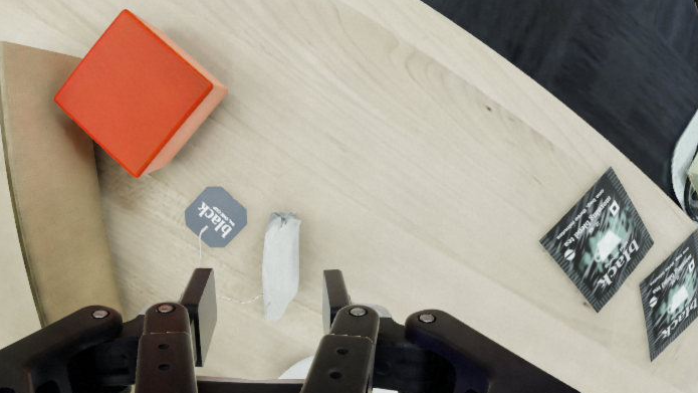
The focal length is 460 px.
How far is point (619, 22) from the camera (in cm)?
107.0
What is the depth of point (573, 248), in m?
0.24
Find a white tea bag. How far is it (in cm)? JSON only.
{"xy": [286, 229], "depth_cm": 20.9}
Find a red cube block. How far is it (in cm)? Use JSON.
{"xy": [132, 59], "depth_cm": 17.8}
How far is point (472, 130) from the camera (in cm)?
23.4
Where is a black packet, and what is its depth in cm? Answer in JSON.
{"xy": [684, 282], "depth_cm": 24.0}
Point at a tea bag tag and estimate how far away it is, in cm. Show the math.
Pixel: (215, 216)
Endpoints: (189, 206), (227, 244)
Size in the image = √((227 - 189)² + (244 - 206)²) = 54 px
Physical size ≈ 2.8 cm
Depth = focal length · physical size / size in the image = 460 · 2.8 / 54 = 23.9 cm
